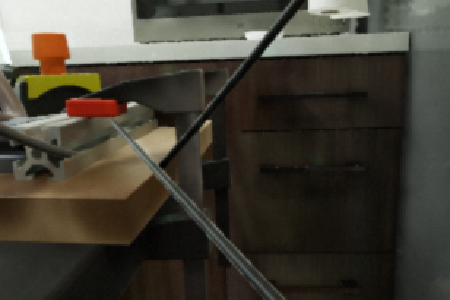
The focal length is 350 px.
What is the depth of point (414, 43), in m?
0.707
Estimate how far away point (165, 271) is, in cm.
85.3
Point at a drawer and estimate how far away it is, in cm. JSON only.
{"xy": [358, 97], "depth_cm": 75.0}
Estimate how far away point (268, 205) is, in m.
0.806
